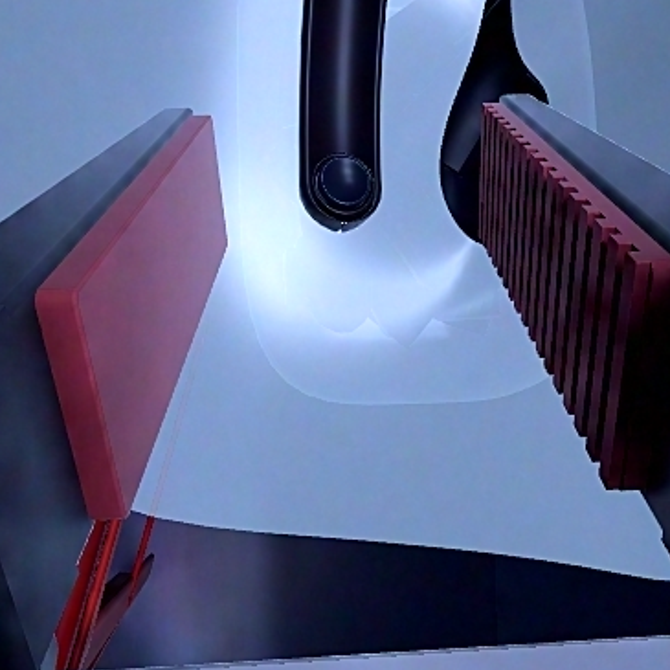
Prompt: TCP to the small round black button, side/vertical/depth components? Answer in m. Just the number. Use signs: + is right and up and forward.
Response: [-0.004, -0.031, 0.107]

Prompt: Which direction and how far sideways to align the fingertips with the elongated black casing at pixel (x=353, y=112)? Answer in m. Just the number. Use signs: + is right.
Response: 0.003

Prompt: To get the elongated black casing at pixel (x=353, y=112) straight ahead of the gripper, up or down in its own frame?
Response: down

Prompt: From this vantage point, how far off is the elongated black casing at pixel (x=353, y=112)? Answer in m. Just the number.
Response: 0.241

